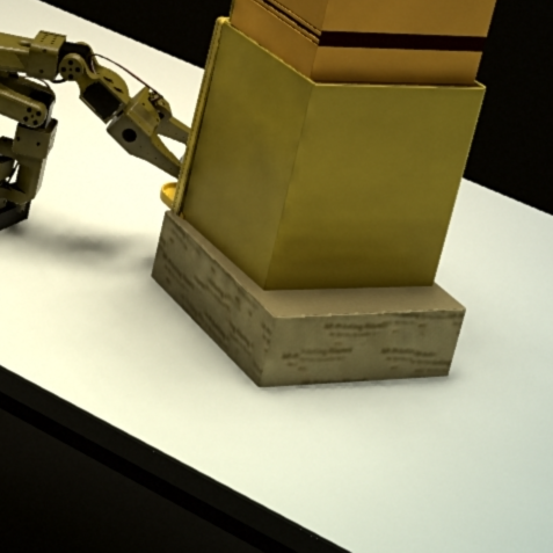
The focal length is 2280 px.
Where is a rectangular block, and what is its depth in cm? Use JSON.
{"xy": [337, 337], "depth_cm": 208.9}
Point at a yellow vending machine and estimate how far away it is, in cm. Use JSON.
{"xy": [318, 49], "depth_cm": 201.9}
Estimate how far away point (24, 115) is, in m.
2.226
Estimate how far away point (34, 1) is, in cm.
304.9
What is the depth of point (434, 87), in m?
2.083
